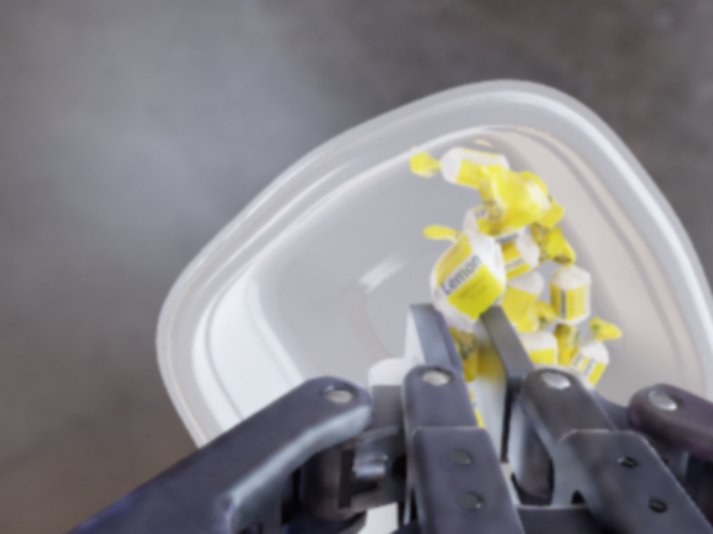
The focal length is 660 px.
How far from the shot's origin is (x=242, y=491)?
9.4 cm

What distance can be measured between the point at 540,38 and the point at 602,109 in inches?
1.47

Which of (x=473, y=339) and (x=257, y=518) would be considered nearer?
(x=257, y=518)

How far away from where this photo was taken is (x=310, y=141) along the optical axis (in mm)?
251

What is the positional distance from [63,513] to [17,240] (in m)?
0.13

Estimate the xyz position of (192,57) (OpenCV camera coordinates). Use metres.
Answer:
(-0.060, -0.077, 0.240)

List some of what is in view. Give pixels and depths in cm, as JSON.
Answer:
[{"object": "sweet", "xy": [513, 204], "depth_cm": 15.0}]

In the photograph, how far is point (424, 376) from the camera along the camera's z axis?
12.3cm

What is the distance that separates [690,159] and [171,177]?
0.20 m

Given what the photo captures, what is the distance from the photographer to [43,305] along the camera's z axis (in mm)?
273

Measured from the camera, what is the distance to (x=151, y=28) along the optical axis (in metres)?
0.24

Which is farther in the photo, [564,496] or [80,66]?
[80,66]

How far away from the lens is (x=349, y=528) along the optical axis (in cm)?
11.8

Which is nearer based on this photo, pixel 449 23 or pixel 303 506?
pixel 303 506

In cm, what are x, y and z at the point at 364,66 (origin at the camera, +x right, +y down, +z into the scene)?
(0.3, -7.5, 24.2)

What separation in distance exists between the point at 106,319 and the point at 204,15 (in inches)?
5.02

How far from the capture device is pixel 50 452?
0.971ft

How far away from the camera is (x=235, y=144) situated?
251 millimetres
